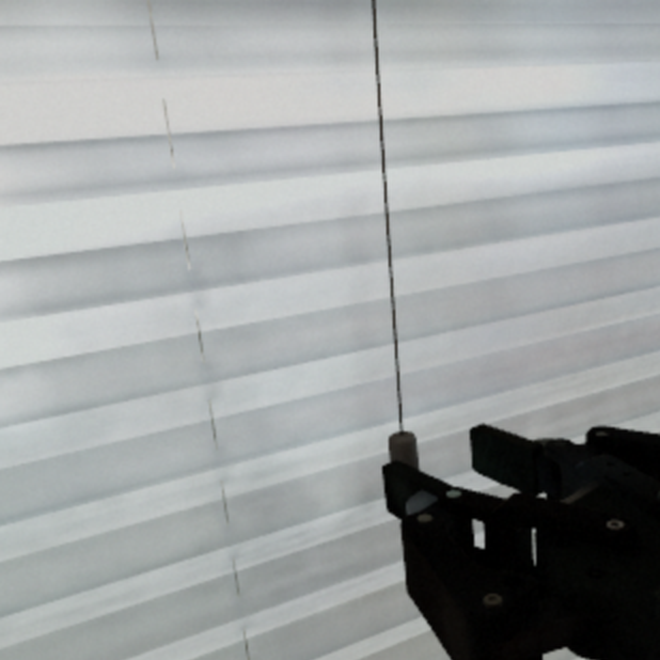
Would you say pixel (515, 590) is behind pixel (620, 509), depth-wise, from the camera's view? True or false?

false

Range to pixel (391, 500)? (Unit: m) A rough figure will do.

0.27 m

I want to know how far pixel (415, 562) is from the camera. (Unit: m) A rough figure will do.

0.21 m

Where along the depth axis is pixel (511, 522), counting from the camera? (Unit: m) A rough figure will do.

0.21 m

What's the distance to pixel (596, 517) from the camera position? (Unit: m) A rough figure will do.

0.20 m

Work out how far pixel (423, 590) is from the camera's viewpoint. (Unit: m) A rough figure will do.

0.21 m

